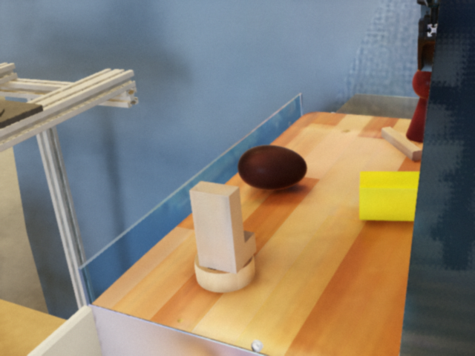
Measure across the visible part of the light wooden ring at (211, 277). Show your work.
Real size ≈ 3.9 cm
Opposite edges: (195, 272), (254, 274)
Size in the image = √((254 - 195)² + (274 - 272)²) = 59 px
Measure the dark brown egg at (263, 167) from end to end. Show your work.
Real size ≈ 5.9 cm
Opposite edges: (237, 167), (307, 167)
Size in the image = 307 - 237 = 70 px
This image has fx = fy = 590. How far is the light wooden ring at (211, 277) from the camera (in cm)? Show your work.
Depth = focal length · real size / size in the image = 590 · 3.9 / 59 = 39.0 cm
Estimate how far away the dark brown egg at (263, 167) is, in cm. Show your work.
Depth = focal length · real size / size in the image = 590 · 5.9 / 70 = 49.7 cm
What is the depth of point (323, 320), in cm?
35.4
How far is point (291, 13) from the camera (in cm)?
74.1
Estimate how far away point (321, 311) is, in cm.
36.1
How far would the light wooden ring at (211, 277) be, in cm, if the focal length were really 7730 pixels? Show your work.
Depth = focal length · real size / size in the image = 7730 · 3.9 / 59 = 511.0 cm
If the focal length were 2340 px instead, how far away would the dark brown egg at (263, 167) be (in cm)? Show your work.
Depth = focal length · real size / size in the image = 2340 · 5.9 / 70 = 197.2 cm
